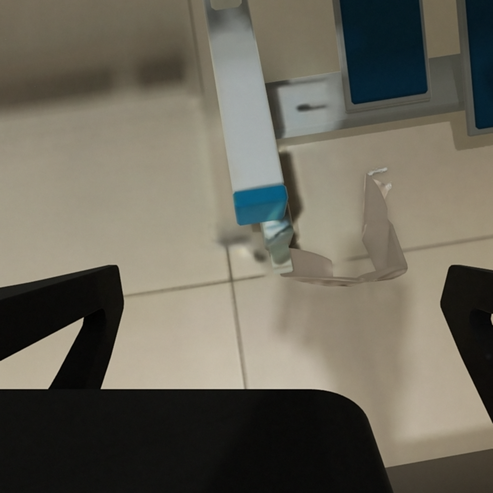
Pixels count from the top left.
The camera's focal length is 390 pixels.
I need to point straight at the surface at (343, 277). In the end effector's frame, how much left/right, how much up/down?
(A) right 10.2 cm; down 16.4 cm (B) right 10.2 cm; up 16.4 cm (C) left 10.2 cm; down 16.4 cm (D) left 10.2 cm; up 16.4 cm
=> A
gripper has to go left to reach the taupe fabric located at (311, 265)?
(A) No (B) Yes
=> A
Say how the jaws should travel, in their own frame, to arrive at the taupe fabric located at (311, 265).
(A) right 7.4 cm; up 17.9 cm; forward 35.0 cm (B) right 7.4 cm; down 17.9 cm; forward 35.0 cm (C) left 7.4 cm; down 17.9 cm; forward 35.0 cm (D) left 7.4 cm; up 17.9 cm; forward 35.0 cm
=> B
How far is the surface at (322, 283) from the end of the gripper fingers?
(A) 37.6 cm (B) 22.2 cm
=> A
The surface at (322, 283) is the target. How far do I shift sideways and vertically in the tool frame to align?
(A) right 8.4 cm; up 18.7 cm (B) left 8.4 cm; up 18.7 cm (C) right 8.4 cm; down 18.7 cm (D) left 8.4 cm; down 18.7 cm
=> C
